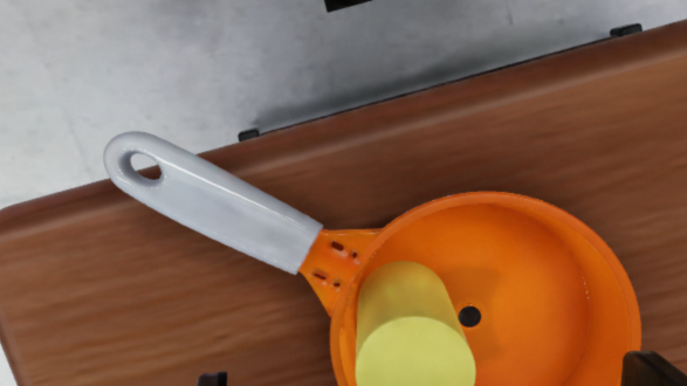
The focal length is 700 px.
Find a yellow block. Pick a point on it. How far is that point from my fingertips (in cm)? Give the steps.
Where the fingertips would meet: pixel (414, 373), depth ≈ 16.9 cm
Yellow block: pixel (404, 370), depth ≈ 17.5 cm
Ahead = object depth - fingertip depth = 17.5 - 16.9 = 0.6 cm
Right of the fingertips ≈ -0.2 cm
Down from the fingertips ≈ 0.0 cm
Distance = √(ahead² + right² + down²) = √(0.6² + (-0.2)² + 0.0²) = 0.6 cm
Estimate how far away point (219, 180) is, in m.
0.195
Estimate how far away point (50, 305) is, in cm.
23.7
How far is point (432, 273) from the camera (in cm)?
22.5
